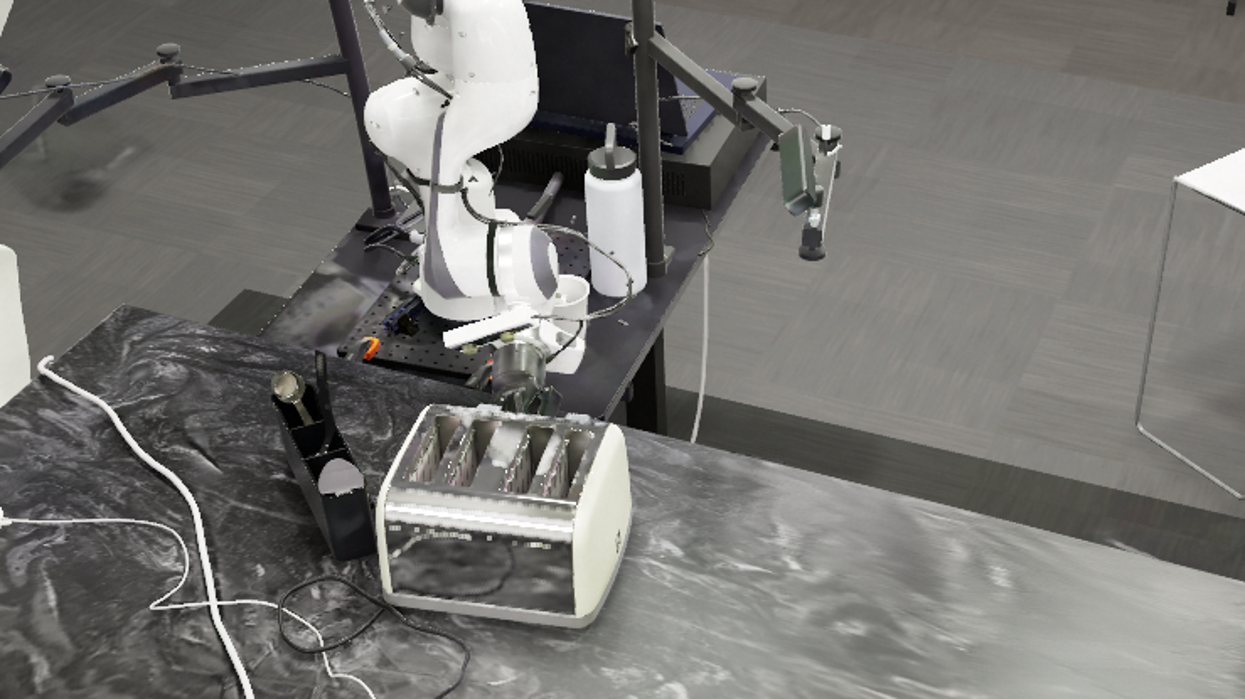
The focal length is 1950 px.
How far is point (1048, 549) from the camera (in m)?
2.59
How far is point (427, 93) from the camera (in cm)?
283.8
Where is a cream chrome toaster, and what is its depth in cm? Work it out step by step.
Position in the image: (457, 546)
Edges: (379, 496), (629, 528)
Size in pixels = √((629 - 379)² + (528 - 496)²) = 252 px
Actual size ≈ 33.1 cm
Depth = focal length × actual size / size in pixels = 1950 × 33.1 / 252 = 256.1 cm
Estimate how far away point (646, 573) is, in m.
2.54
